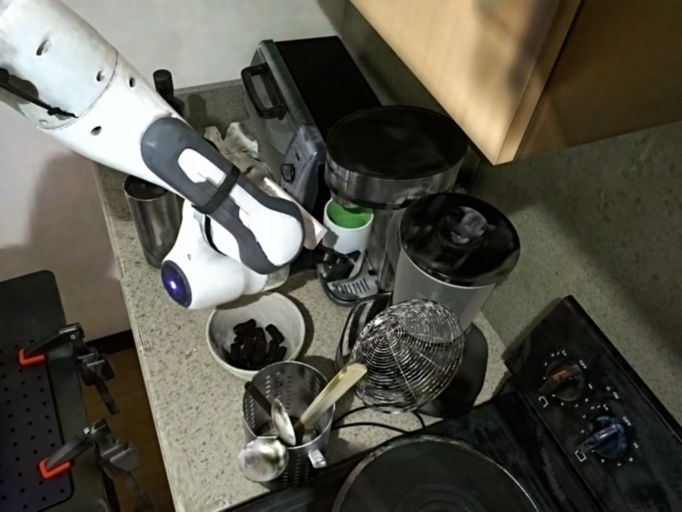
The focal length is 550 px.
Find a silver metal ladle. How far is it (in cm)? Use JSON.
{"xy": [273, 463], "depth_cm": 65.7}
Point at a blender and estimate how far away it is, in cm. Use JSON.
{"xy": [461, 225], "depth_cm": 69.3}
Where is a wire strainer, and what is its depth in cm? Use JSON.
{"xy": [361, 400], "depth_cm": 65.7}
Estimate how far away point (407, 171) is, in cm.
80.3
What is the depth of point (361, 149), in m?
0.82
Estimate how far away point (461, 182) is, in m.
0.98
